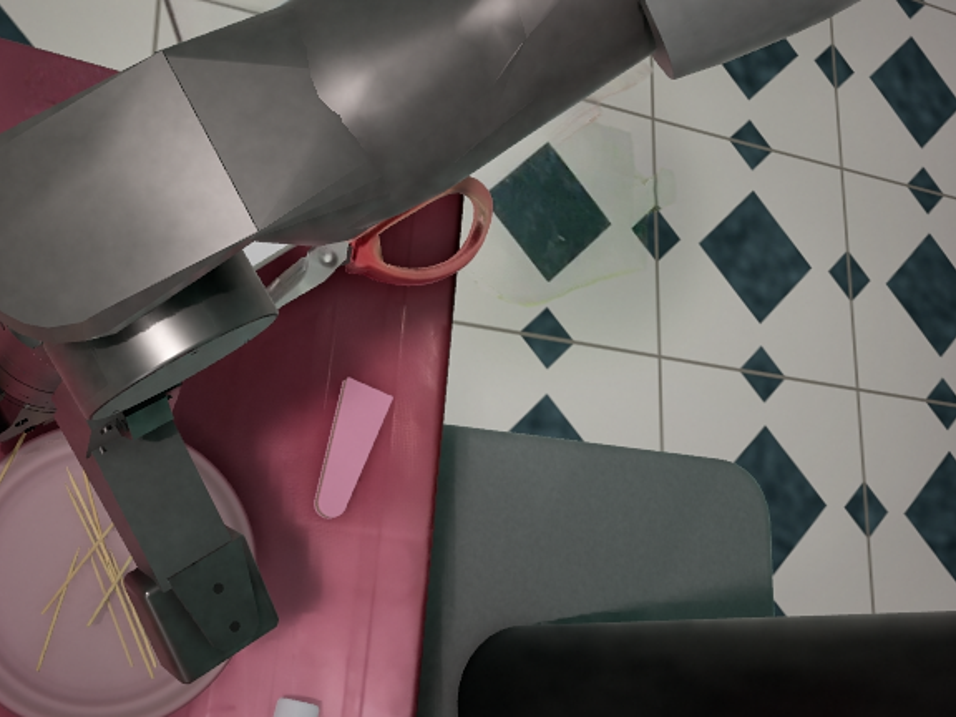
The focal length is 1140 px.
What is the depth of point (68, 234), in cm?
29.3
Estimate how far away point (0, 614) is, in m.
0.562
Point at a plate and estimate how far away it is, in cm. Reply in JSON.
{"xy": [29, 507], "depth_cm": 57.9}
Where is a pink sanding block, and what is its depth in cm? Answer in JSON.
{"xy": [339, 465], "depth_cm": 64.7}
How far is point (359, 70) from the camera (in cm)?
29.9
